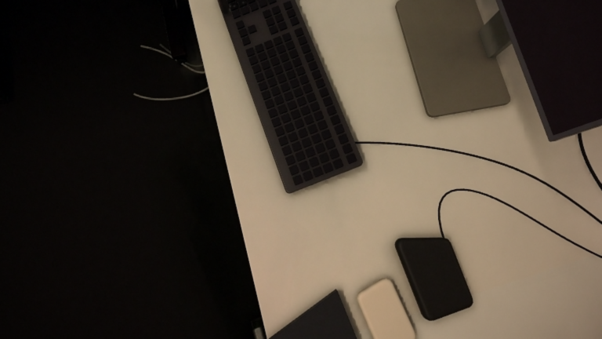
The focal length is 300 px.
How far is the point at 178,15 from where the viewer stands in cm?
146.6

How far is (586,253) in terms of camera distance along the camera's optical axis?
52.6 centimetres

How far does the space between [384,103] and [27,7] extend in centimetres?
199.5

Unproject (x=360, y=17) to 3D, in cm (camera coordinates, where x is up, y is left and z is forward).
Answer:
(31.2, -12.3, 62.0)

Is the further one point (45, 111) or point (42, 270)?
point (45, 111)

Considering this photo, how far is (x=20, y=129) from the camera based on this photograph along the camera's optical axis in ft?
4.669

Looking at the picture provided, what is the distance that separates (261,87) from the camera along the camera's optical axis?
56.3cm

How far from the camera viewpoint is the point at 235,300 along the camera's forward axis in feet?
4.198

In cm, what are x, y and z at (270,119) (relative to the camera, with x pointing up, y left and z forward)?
(9.1, 5.7, 55.4)

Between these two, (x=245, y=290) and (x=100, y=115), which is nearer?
(x=245, y=290)

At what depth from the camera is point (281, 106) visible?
0.553 meters

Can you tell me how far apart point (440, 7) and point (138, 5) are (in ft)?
5.196

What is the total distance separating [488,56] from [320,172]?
1.343 feet

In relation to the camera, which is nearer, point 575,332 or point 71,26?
point 575,332

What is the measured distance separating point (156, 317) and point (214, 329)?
0.815ft

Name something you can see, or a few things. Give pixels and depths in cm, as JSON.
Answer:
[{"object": "black rectangular box", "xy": [424, 273], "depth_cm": 49.2}, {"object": "white rounded block", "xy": [389, 308], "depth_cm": 48.5}, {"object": "keyboard", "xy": [272, 45], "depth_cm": 57.7}]

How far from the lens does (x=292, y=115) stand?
0.548 metres

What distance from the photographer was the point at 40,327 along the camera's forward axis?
1241mm
